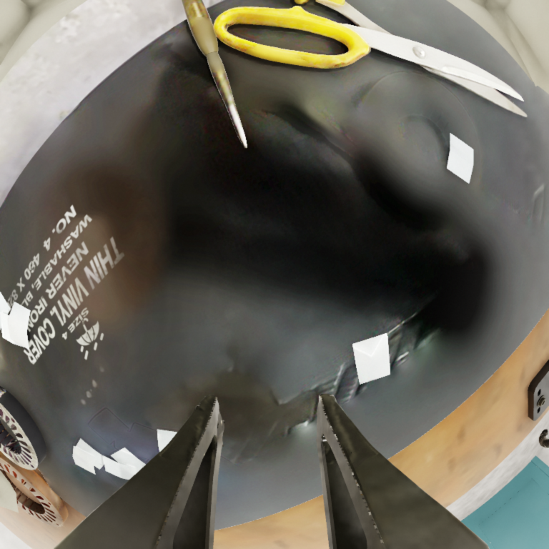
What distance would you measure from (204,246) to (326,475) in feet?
0.384

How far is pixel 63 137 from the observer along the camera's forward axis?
122mm

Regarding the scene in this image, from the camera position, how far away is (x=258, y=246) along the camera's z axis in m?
0.141

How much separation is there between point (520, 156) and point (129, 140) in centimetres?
28.0

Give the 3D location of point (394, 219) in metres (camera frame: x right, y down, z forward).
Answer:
(0.068, -0.031, 0.144)

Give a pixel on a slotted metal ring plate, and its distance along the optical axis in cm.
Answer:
(23, 450), 13.2 cm

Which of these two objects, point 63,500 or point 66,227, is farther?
point 63,500

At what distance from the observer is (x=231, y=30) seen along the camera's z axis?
120 mm

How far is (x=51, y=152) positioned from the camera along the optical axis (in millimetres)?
122

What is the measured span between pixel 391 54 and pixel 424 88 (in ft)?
0.103

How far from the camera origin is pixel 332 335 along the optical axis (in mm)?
150

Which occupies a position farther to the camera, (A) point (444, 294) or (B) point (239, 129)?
(A) point (444, 294)

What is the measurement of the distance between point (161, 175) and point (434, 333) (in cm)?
18.9

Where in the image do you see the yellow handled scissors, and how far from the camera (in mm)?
(354, 35), 116 mm

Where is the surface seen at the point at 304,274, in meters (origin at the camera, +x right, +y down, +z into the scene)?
(0.016, 0.000, 0.144)

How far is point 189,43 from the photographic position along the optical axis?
0.120 meters

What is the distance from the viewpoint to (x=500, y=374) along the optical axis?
174 mm

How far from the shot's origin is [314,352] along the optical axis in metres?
0.151

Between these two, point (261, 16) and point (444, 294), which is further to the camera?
point (444, 294)
